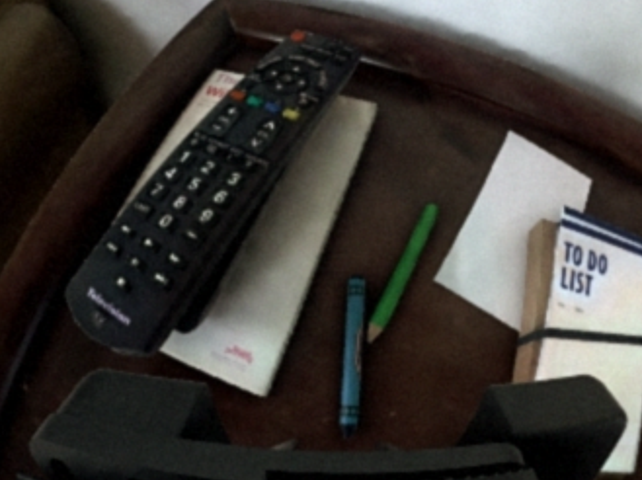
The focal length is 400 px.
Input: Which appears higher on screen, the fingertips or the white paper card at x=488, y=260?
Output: the white paper card at x=488, y=260
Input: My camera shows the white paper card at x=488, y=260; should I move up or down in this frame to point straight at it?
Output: up
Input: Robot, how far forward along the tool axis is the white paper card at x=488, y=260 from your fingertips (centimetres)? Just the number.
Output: 9
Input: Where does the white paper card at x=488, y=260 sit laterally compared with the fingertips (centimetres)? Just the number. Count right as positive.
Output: 8
